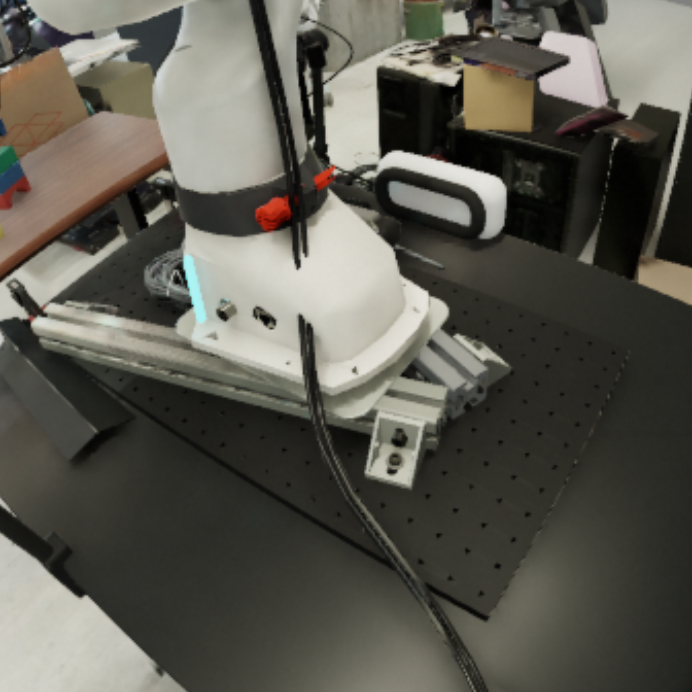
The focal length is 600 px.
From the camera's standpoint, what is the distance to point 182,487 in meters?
0.502

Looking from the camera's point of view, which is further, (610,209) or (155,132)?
(610,209)

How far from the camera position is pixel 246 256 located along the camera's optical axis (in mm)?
451

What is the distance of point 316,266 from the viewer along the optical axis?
448mm

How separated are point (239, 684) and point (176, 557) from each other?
0.122m

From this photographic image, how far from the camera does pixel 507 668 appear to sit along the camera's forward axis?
363mm

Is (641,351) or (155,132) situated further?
(155,132)

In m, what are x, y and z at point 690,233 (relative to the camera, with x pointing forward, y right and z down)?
(1.493, 0.973, -0.332)

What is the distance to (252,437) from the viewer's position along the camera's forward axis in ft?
1.698

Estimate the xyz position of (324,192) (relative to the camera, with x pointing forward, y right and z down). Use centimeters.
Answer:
(46.8, -1.7, -12.2)

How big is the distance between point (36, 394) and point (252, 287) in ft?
0.999

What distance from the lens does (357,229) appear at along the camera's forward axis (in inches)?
18.78

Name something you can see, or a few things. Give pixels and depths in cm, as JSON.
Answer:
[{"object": "dark grey angled sheet", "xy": [73, 421], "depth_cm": 54.9}]

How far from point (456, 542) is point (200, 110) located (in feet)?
1.183

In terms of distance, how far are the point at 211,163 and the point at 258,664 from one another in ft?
1.186

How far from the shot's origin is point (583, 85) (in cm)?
153.8

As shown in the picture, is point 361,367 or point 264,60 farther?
point 361,367

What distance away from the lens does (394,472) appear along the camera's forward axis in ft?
1.565
